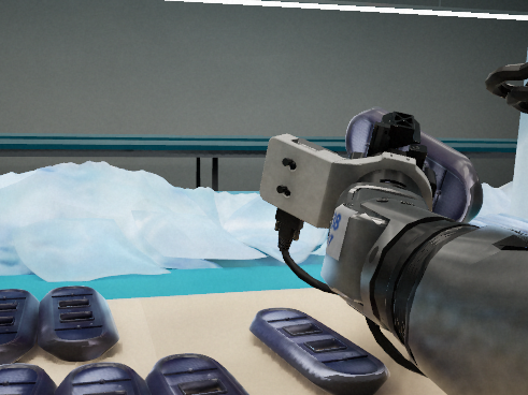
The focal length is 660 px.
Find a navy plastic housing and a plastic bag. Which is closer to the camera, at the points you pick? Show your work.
Navy plastic housing: pixel (70, 330), depth ≈ 50.4 cm
Plastic bag: pixel (81, 240), depth ≈ 79.8 cm
Depths: 50.4 < 79.8
Answer: navy plastic housing
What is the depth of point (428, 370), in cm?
25.7
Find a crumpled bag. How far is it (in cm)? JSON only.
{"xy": [168, 194], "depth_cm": 94.8}
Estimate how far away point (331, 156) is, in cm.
43.7
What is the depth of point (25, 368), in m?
0.430
